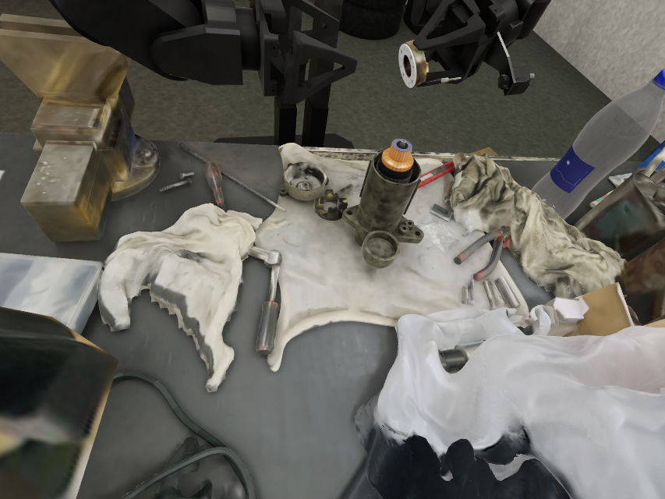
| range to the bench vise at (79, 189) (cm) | 41.6 |
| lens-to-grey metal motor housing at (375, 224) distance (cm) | 46.7 |
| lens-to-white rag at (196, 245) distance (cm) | 44.9 |
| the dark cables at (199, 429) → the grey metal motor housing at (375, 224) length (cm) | 31.0 |
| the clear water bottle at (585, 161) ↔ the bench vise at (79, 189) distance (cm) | 69.3 |
